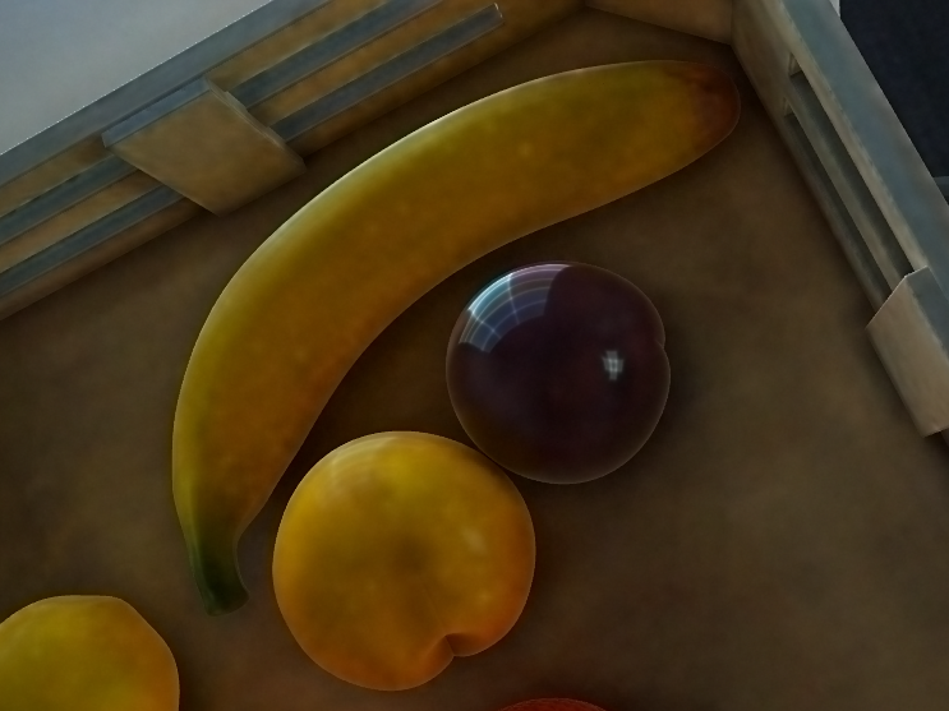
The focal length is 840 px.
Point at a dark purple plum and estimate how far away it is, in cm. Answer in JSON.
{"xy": [572, 340], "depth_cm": 17.9}
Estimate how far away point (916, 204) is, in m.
0.17
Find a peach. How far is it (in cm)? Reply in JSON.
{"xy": [414, 571], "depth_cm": 17.5}
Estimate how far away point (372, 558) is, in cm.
17.4
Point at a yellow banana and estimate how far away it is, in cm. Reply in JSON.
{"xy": [621, 110], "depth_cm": 20.0}
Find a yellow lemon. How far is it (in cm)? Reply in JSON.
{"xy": [86, 679], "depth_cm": 20.0}
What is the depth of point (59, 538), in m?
0.25
